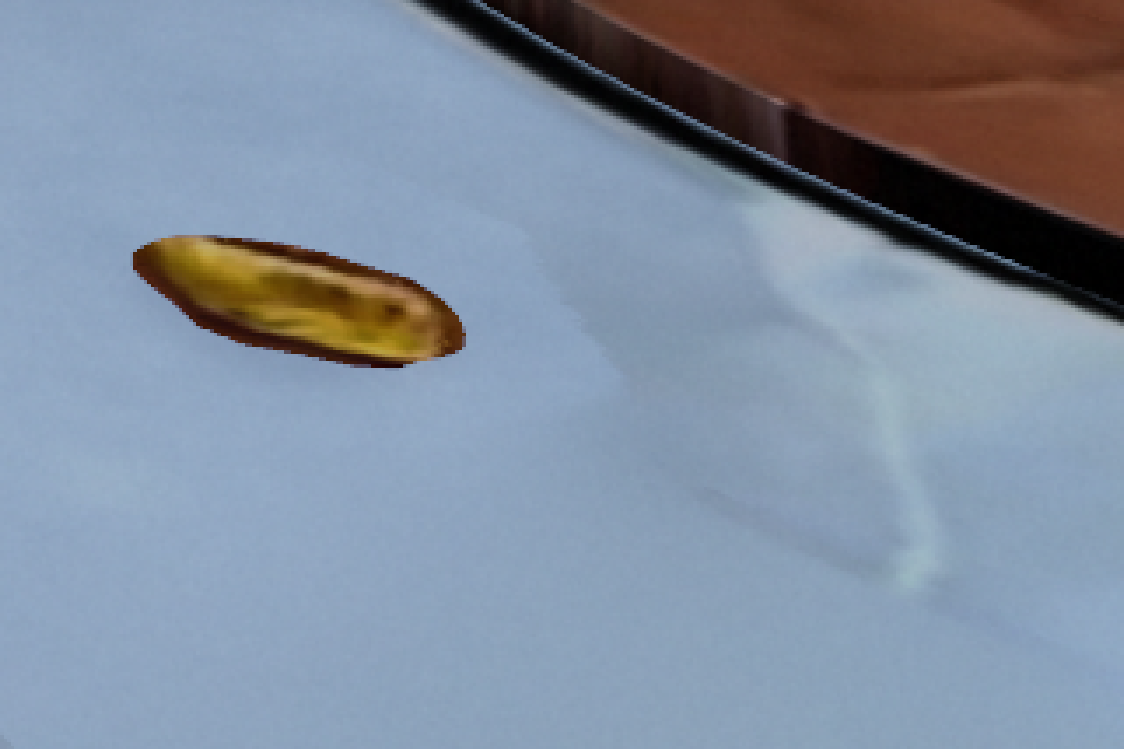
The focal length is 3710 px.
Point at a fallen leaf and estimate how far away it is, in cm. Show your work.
Position in the image: (264, 313)
Opposite edges: (133, 267), (465, 334)
Apparent span = √((465 − 133)² + (334 − 267)²) = 339 px
Real span ≈ 3.7 cm
Distance = focal length × real span / apparent span = 3710 × 3.7 / 339 = 40.5 cm
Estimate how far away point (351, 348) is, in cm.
39.4
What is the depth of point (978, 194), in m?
0.438
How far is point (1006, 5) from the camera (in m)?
0.492
